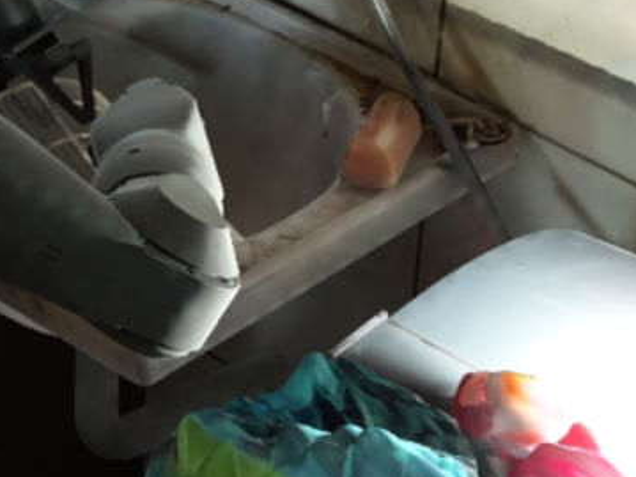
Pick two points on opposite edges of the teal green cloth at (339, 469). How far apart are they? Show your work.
Actual size ≈ 25.0 cm
Opposite edges: (147, 469), (476, 469)
Apparent size = 476 − 147 = 329 px
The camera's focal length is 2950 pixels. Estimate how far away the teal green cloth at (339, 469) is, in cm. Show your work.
Depth = focal length × actual size / apparent size = 2950 × 25.0 / 329 = 224.2 cm
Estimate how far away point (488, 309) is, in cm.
241.6
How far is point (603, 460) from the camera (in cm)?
221.1
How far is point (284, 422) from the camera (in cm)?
225.9
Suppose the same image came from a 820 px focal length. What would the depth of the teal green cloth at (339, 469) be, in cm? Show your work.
Depth = focal length × actual size / apparent size = 820 × 25.0 / 329 = 62.3 cm
